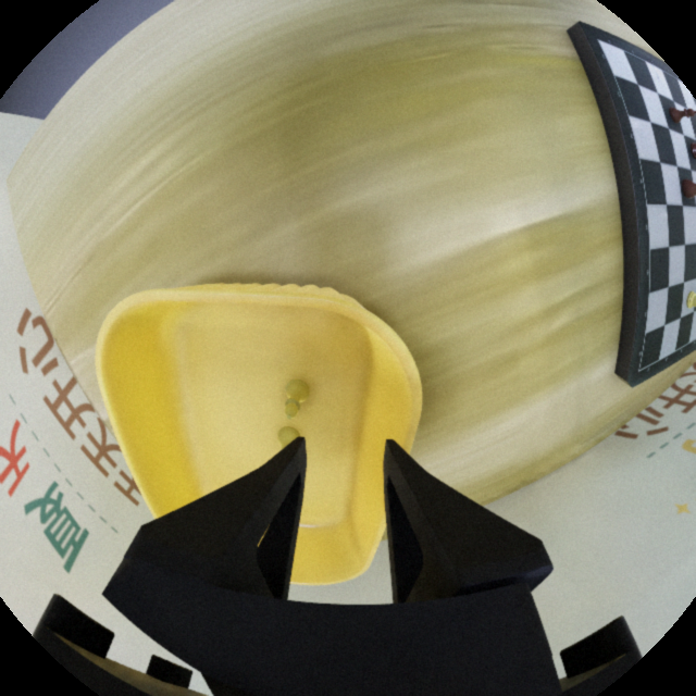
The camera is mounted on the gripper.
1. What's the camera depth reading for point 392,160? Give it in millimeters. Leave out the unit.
144
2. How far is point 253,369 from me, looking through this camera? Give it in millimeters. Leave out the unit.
189
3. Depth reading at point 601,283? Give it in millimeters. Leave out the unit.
167
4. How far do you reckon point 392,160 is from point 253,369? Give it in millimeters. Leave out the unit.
157
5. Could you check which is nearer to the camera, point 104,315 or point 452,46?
point 452,46
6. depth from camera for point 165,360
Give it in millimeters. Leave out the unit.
174
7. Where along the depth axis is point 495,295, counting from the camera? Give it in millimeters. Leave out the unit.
173
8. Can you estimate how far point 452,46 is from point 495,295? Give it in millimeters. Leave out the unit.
175
